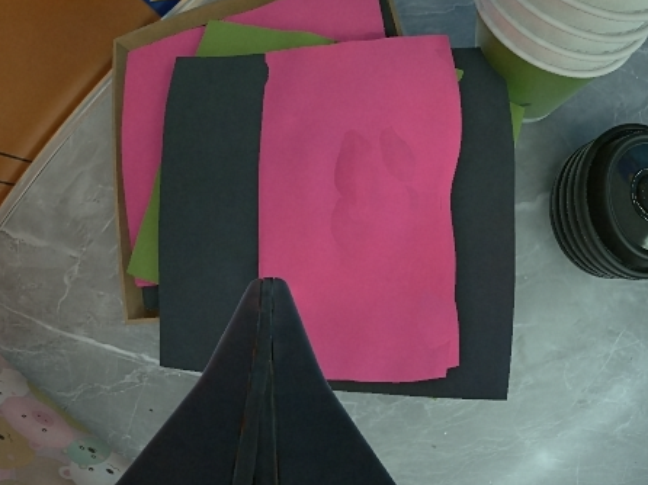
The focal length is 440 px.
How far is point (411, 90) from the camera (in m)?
0.211
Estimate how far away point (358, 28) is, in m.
0.238
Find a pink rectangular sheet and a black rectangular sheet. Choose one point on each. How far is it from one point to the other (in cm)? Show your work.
Pink rectangular sheet: at (365, 228), depth ≈ 21.2 cm
Black rectangular sheet: at (191, 307), depth ≈ 24.8 cm
Gap across the image ≈ 10.3 cm
Depth gap = 24.8 − 21.2 = 3.6 cm
Distance = √(gap across the image² + depth gap²) = √(10.3² + 3.6²) = 10.9 cm
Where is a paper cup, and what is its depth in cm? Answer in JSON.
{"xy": [589, 45], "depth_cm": 13.4}
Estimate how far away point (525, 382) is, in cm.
25.0
